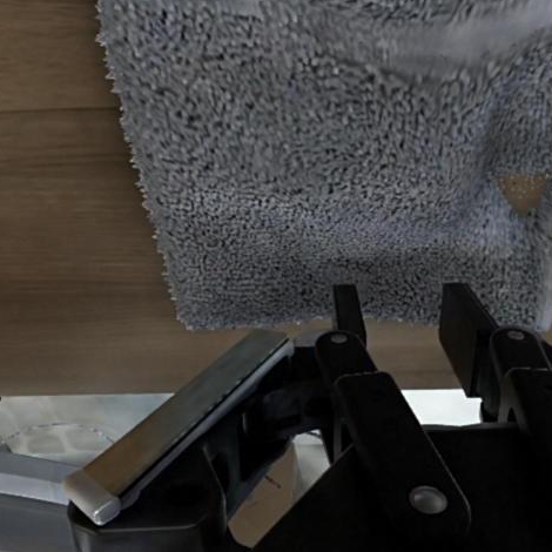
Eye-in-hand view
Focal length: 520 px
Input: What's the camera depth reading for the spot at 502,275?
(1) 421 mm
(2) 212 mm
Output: 2
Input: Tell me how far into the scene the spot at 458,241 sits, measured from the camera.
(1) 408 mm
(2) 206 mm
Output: 2
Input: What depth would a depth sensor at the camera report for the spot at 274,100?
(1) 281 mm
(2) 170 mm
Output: 2
